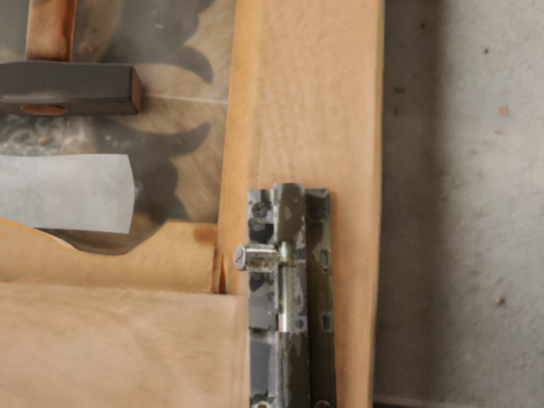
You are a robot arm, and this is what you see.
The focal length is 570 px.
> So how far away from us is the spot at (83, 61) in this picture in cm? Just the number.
28.1
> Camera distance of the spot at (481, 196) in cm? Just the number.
26.4
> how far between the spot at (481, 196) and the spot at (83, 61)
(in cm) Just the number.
20.1
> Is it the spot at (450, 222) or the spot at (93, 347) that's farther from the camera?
spot at (450, 222)
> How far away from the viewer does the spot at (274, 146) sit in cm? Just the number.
23.9
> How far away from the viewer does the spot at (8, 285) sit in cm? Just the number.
23.0
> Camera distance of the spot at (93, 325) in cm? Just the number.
22.6
